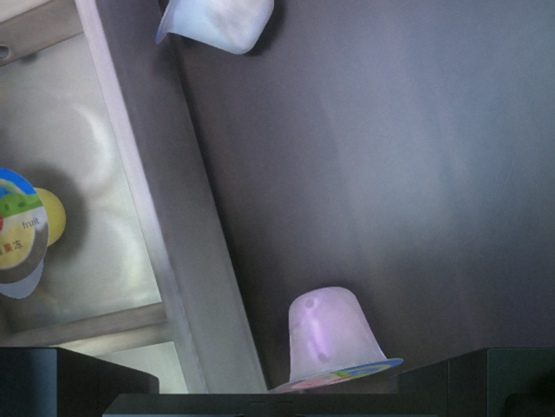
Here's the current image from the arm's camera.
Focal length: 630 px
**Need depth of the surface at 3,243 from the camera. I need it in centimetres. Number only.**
26.5

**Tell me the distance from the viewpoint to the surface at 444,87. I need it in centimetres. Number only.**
23.2

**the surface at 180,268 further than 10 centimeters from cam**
yes

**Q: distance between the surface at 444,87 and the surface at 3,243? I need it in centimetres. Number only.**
18.9

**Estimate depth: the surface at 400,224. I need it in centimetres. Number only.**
24.5

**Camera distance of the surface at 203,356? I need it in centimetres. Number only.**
23.2

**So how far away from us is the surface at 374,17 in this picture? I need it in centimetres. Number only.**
23.7

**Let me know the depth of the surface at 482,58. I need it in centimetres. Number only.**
22.7

